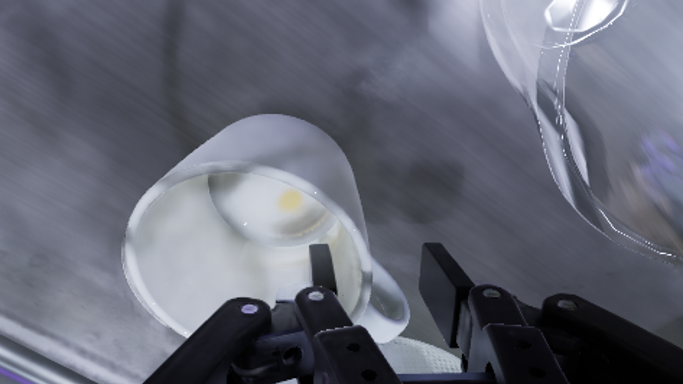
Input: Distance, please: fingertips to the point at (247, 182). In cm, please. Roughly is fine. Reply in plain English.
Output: roughly 8 centimeters
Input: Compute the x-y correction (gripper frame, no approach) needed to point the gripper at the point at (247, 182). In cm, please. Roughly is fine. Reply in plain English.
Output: You'd move 5 centimeters left and 2 centimeters up.
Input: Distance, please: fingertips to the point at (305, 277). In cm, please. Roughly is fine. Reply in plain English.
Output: roughly 5 centimeters
